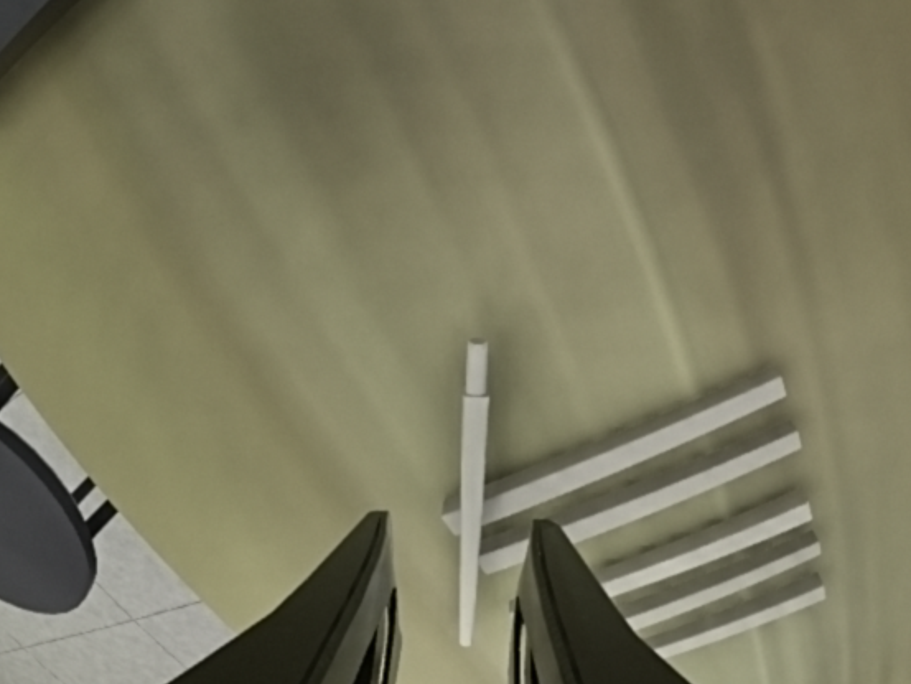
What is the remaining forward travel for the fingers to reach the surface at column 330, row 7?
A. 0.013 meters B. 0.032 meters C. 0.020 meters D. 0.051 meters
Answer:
D.
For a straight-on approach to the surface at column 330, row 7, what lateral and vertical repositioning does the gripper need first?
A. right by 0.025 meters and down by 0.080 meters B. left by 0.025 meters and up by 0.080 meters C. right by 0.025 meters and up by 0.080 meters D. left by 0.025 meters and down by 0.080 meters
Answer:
B.
